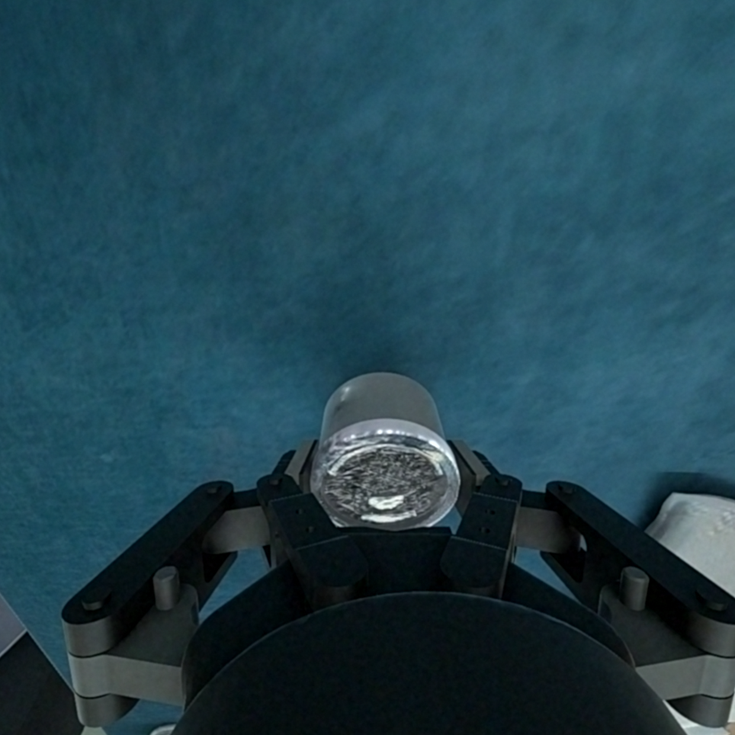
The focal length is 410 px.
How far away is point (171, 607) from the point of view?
90 mm

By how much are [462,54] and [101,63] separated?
0.426 ft

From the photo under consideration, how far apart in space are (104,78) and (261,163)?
6.0 cm

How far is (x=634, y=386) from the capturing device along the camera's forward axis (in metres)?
0.226

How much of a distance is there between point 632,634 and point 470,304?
14.3 cm

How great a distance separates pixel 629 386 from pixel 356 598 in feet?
0.691

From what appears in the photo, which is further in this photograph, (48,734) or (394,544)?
(48,734)

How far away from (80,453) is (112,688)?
0.195 meters

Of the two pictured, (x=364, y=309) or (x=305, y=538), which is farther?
(x=364, y=309)

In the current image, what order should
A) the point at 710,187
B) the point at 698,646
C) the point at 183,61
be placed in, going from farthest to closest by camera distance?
1. the point at 710,187
2. the point at 183,61
3. the point at 698,646

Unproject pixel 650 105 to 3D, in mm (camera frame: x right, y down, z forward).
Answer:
(109, -101, 160)

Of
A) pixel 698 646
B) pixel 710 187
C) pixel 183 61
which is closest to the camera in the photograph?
pixel 698 646

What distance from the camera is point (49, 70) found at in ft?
0.483

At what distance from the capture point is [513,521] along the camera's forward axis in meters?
0.102

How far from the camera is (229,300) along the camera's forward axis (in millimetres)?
193

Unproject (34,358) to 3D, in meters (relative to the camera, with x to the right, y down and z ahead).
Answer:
(-0.167, -0.004, 0.204)

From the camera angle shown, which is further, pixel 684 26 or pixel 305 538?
pixel 684 26

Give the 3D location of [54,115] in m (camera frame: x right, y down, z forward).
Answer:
(-0.118, -0.095, 0.154)

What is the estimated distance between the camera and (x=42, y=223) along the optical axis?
0.173 m

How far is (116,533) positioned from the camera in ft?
0.888

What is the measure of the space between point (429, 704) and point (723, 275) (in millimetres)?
239

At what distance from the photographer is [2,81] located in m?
0.148

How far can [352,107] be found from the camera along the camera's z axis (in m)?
0.156
